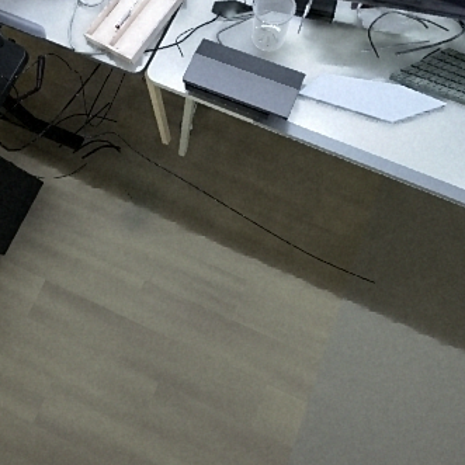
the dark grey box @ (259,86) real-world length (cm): 30.0
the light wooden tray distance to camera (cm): 121.9
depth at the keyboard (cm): 111.3
